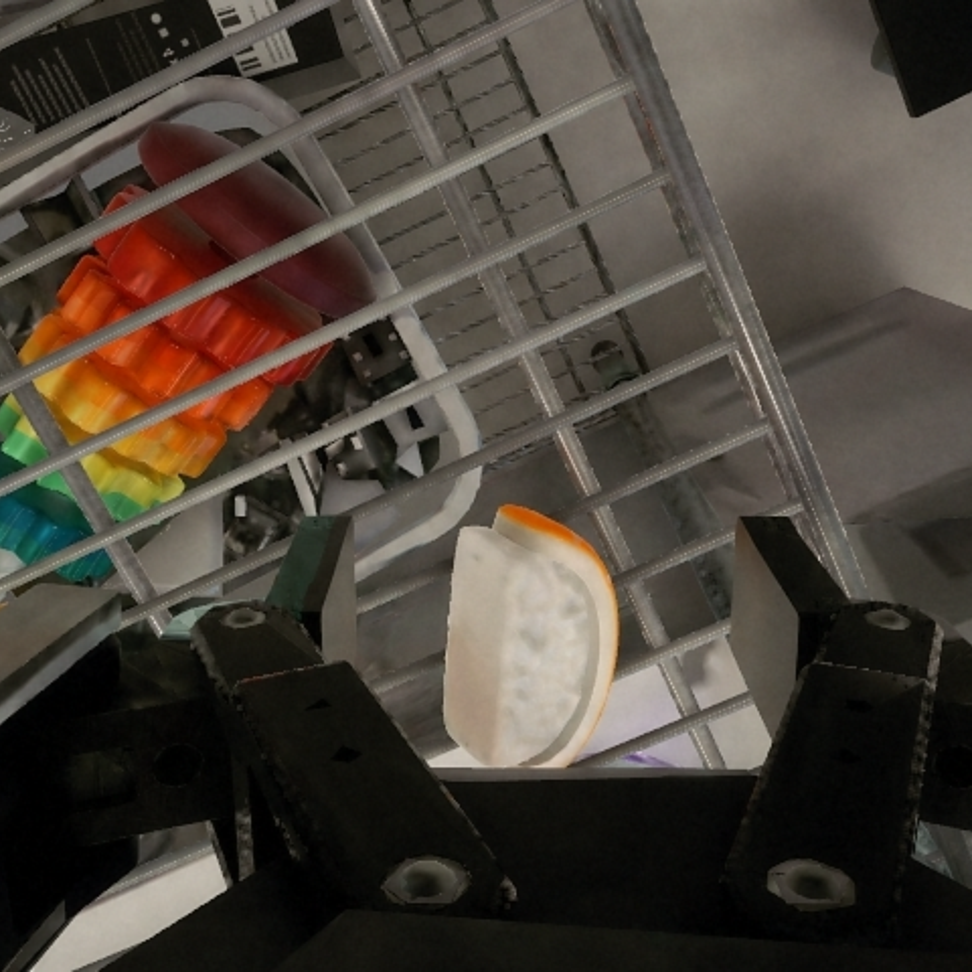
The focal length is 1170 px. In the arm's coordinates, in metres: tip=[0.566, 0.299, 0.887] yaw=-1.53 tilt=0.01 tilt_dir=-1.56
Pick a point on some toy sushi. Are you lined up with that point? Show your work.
Toy sushi: pixel (517, 677)
Where the gripper would land: (488, 205)
Error right in the picture ≈ -0.001 m
Error up in the picture ≈ -0.045 m
Picture right, in the arm's axes = (cos(yaw), sin(yaw)) = (cos(-1.53), sin(-1.53)) = (0.041, -0.999)
Picture up, in the arm's axes = (-sin(yaw), cos(yaw)) = (0.999, 0.041)
Move = error right * picture right + error up * picture up = -0.001 * (0.041, -0.999) + (-0.045) * (0.999, 0.041) = (-0.045, -0.001) m
Goal = tip + move = (0.566, 0.299) + (-0.045, -0.001) = (0.521, 0.298) m
Distance to move = sqrt((-0.045)^2 + (-0.001)^2) = 0.045 m
Lined up (within 0.02 m)? 0.045 >= 0.02, so no
